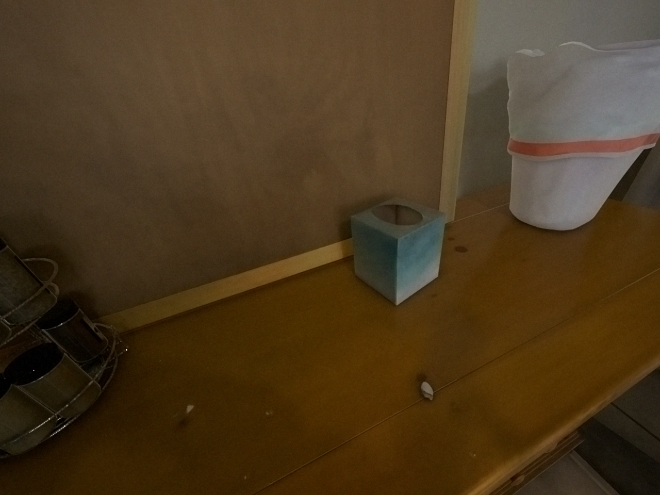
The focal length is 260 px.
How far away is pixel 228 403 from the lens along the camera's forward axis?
1.067 feet

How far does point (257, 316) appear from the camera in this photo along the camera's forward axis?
0.44 metres

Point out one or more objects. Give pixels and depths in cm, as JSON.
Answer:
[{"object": "teal tissue box", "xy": [397, 265], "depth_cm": 38.9}, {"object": "bin", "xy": [574, 117], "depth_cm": 42.4}]

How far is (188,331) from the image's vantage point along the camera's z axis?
433 millimetres

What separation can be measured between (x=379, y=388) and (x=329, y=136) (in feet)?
1.27

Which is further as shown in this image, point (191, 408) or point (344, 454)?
point (191, 408)

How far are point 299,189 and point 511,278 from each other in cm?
40.7

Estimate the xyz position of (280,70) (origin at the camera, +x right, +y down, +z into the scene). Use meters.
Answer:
(-0.071, -0.257, 0.373)

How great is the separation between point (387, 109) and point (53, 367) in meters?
0.58

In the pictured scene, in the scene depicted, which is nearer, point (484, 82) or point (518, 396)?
point (518, 396)

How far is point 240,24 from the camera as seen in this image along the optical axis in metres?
0.34

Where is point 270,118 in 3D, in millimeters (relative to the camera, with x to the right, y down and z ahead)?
(-91, -197, 394)

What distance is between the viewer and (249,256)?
0.47 m

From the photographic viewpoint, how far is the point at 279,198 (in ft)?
1.48

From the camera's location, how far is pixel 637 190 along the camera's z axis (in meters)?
1.03

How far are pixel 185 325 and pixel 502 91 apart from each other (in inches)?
35.36

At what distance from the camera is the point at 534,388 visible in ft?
0.99

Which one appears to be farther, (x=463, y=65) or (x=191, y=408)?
(x=463, y=65)
